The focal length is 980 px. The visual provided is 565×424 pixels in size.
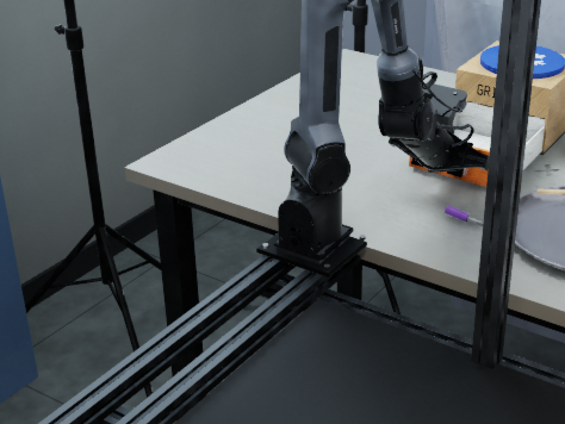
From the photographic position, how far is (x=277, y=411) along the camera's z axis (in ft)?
3.76

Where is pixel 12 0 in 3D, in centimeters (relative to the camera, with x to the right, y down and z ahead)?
(-62.1, -48.9, 233.7)

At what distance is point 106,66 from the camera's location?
264.5 centimetres

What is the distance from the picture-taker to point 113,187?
2795mm

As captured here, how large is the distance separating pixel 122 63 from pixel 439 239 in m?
1.48

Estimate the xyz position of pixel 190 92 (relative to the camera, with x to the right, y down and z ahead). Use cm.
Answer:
(-27.2, -35.6, 295.9)

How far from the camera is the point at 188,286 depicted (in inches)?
70.16

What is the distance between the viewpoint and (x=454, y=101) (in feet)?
4.78

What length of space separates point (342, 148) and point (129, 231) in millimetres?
1674

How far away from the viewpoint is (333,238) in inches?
54.34

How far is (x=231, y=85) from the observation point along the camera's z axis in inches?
122.83

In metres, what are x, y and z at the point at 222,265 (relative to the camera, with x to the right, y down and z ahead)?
(-0.168, 0.150, 2.799)

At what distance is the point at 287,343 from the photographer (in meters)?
1.26

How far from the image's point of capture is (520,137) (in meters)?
1.06
